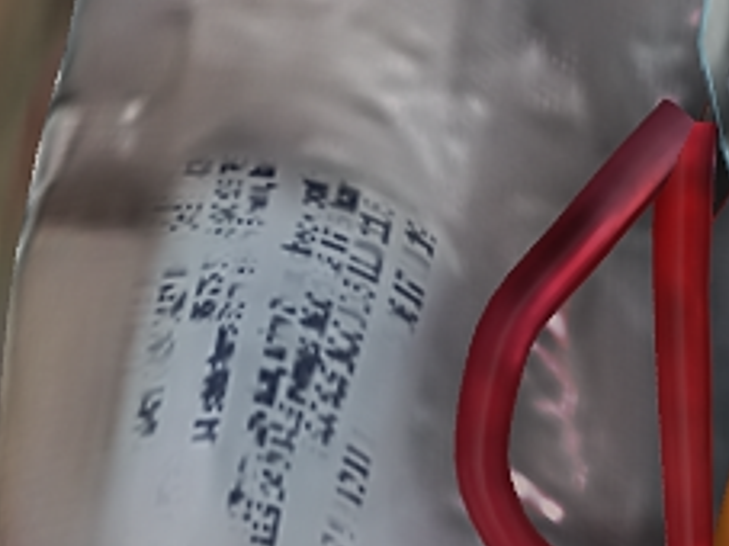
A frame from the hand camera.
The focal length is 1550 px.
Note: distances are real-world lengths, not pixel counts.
A straight line from the point at [117, 483] to the point at [46, 239] would be 5 centimeters long.
The range from the camera to the point at [117, 483] is 30 centimeters.
The distance between the camera and the point at [142, 4] comes out to 31 centimeters.
The point at [614, 27] has a depth from the camera of 30 centimeters.
In the real scene, the point at [319, 232] and the point at [602, 419] are separated by 7 centimeters, point to point.
Looking through the camera, the point at [319, 232] is about 28 centimeters away.
The point at [550, 197] lies at roughly 30 centimeters from the camera.
The camera is separated from the point at [46, 239] by 31 centimeters.
